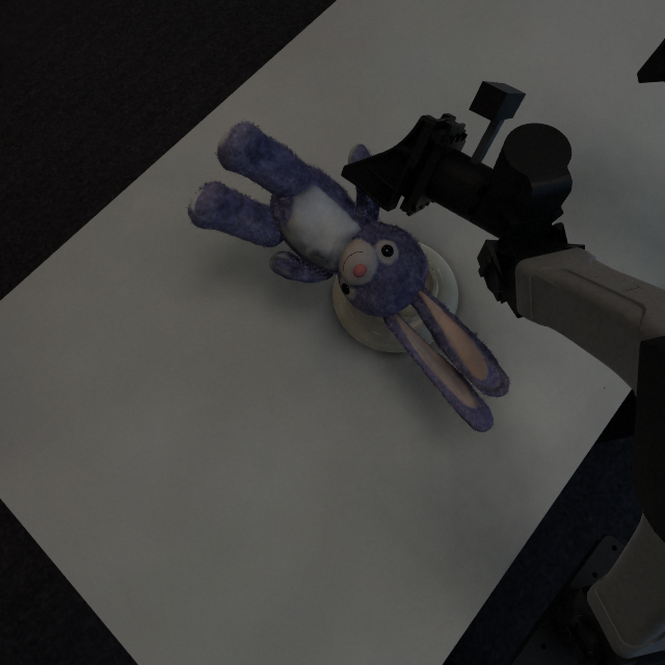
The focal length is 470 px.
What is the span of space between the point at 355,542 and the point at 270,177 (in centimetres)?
45.2

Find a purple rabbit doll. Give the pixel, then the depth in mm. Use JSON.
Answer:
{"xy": [374, 257], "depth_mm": 524}

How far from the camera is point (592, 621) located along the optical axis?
1.429 ft

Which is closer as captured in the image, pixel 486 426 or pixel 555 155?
pixel 555 155

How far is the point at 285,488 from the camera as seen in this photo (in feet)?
2.04

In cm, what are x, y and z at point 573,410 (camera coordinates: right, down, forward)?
(32.1, 10.5, 63.1)

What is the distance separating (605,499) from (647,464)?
1.22 meters

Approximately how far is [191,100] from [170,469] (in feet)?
5.50

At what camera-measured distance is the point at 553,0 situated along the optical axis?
2.873 ft

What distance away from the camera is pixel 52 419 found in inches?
26.46

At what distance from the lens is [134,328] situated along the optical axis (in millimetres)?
710

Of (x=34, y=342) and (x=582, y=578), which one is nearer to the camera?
(x=582, y=578)

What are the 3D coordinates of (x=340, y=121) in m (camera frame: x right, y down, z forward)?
(0.013, -0.364, 0.815)

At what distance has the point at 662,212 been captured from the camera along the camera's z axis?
719mm

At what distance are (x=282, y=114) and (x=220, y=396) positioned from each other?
502mm

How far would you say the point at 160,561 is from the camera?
60.1 centimetres

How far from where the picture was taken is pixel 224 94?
1861mm
